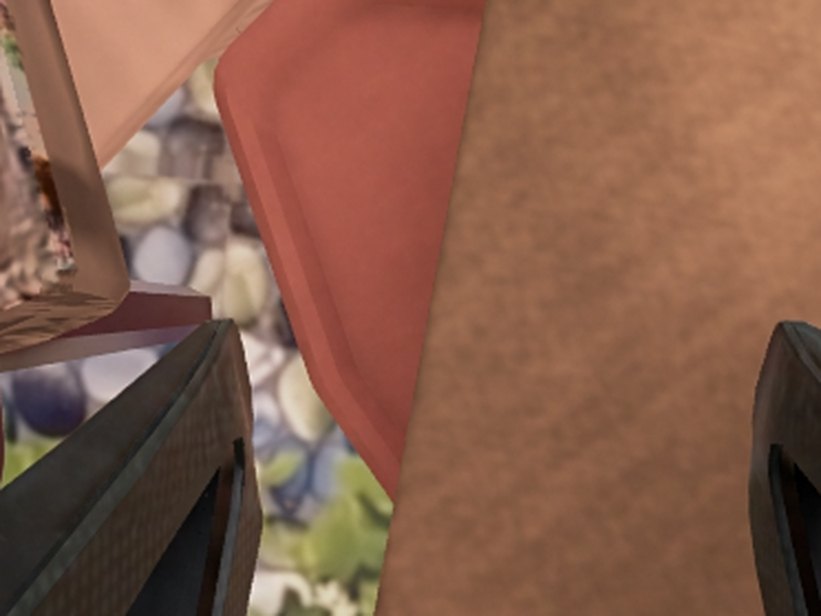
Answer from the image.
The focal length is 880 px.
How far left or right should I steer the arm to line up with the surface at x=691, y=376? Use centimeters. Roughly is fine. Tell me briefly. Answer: From here, 5 cm right.
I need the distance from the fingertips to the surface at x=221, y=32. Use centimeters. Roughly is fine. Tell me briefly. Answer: I'd put it at 32 cm.
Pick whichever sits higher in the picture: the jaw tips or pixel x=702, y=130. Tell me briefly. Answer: In the picture, pixel x=702, y=130 appears higher than the jaw tips.
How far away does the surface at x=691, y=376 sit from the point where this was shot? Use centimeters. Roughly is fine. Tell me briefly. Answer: Close to 21 cm.
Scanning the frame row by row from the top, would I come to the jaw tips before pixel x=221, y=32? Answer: No.
